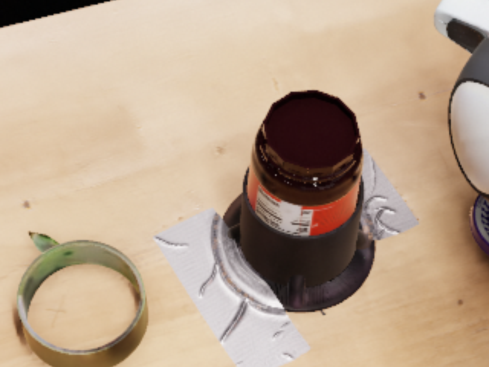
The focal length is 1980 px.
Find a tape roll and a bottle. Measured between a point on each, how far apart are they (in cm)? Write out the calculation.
Tape roll: at (51, 256), depth: about 128.2 cm
Bottle: at (301, 176), depth: about 121.4 cm
Gap in the image plane: about 17.3 cm
Depth gap = 128.2 - 121.4 = 6.8 cm
Distance = sqrt(gap in the image plane^2 + depth gap^2) = sqrt(17.3^2 + 6.8^2) = 18.6 cm
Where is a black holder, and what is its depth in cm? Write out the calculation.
Position in the image: (304, 274)
Opposite edges: (227, 236), (375, 248)
Apparent span = sqrt((375 - 227)^2 + (248 - 236)^2) = 148 px
Real span: about 10.0 cm
Distance = focal length * real span / apparent span = 1980 * 10.0 / 148 = 133.8 cm
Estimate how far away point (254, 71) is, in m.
1.414
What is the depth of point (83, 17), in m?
1.426
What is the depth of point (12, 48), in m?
1.403
